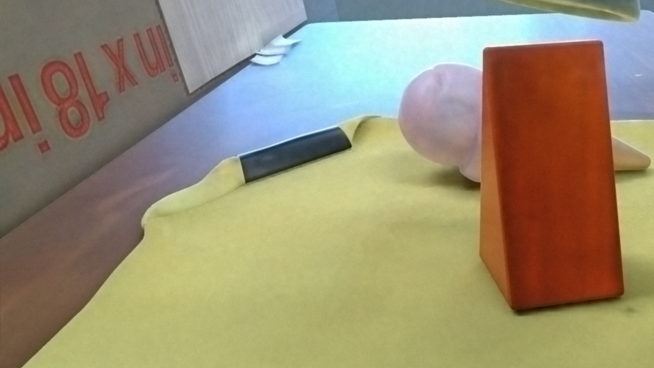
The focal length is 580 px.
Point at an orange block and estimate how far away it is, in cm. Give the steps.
Position in the image: (540, 188)
Edge pixels: (532, 43), (554, 304)
Size in pixels = √((554 - 532)² + (304 - 43)²) = 262 px
Real size ≈ 6.2 cm
Distance from the camera = focal length · real size / size in pixels = 580 · 6.2 / 262 = 13.7 cm
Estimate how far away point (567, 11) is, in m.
0.12
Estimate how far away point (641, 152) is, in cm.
20.6
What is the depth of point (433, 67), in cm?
19.9
